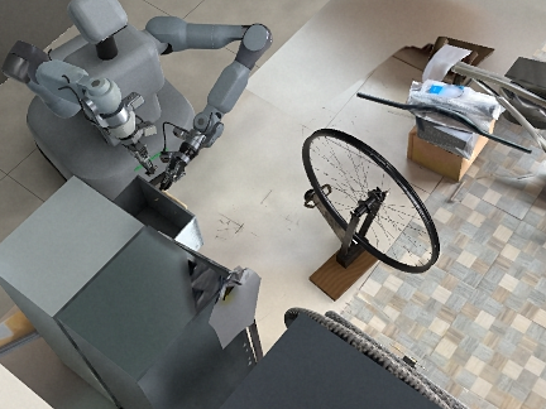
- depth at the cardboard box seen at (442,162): 3.45 meters.
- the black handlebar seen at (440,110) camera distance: 3.22 meters.
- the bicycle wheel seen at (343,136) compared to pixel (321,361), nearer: Pixel (321,361).
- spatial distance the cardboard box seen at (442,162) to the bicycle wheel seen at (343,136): 0.84 meters.
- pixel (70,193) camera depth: 2.66 meters.
